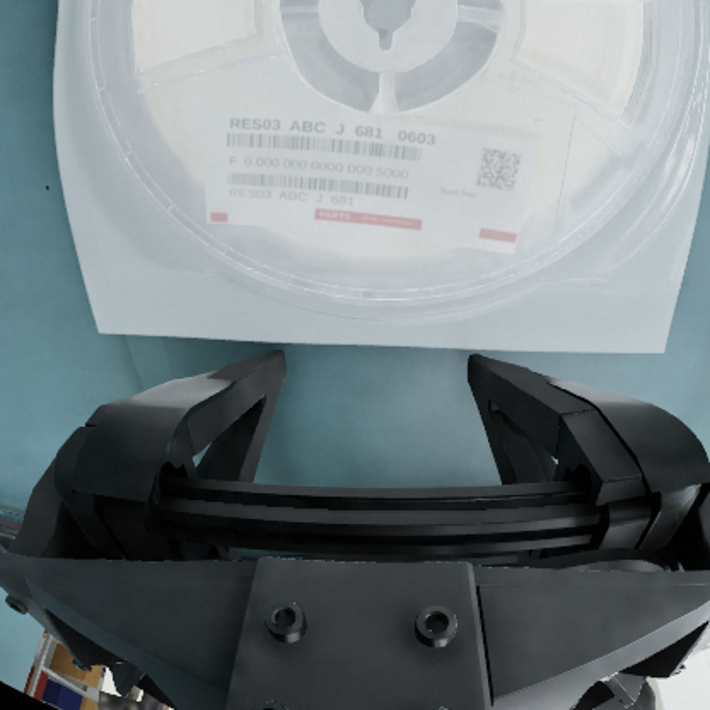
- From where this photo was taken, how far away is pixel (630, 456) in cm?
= 7.6
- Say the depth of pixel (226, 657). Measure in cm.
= 4.6
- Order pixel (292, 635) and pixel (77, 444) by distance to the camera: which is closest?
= pixel (292, 635)
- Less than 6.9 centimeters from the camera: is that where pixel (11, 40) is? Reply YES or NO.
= NO
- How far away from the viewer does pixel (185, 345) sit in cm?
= 17.6
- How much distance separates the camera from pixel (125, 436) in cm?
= 8.6
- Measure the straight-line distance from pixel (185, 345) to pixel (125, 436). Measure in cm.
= 9.4
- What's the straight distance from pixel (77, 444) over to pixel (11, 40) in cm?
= 14.4
